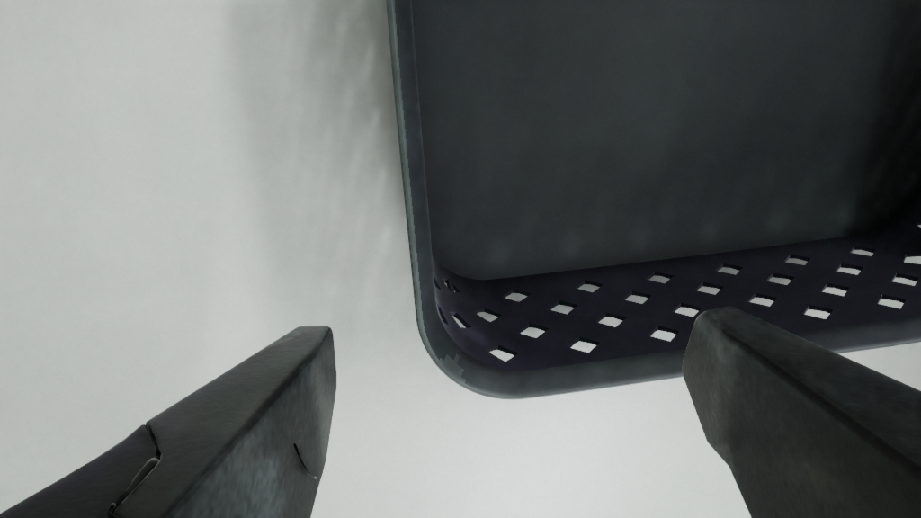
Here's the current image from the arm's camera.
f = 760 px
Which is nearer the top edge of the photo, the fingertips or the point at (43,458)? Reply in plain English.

The fingertips are closer to the top edge than the point at (43,458).

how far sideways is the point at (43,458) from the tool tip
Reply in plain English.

14.6 centimeters left, more or less.

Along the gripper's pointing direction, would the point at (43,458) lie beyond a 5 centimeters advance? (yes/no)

Yes

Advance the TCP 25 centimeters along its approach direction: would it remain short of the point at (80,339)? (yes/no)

No

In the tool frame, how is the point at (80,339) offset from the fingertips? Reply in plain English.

Move the gripper 12.6 centimeters left, 6.3 centimeters down and 12.0 centimeters forward.

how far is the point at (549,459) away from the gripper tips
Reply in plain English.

Looks like 19.8 centimeters.

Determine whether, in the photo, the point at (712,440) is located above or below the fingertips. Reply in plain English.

The point at (712,440) appears below the fingertips in the photo.

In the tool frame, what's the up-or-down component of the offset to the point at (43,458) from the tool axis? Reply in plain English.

Target offset 10.7 centimeters down.

